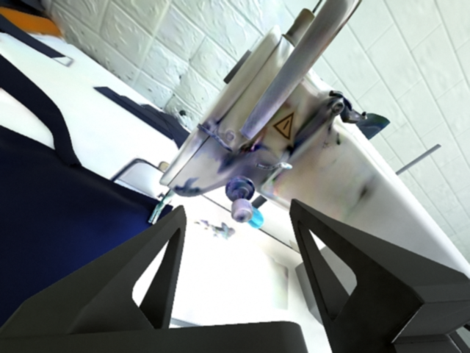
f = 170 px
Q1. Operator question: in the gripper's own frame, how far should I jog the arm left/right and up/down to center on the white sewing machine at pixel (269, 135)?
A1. The alignment correction needed for the white sewing machine at pixel (269, 135) in the tool frame is 22 millimeters to the right and 44 millimeters up.

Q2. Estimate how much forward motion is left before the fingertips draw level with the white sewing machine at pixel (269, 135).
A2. Roughly 23 millimeters ahead of the tips.

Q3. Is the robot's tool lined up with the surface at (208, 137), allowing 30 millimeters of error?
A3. no

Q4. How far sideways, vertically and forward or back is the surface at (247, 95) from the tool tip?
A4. Should be 7 millimeters to the right, 68 millimeters up and 34 millimeters forward.

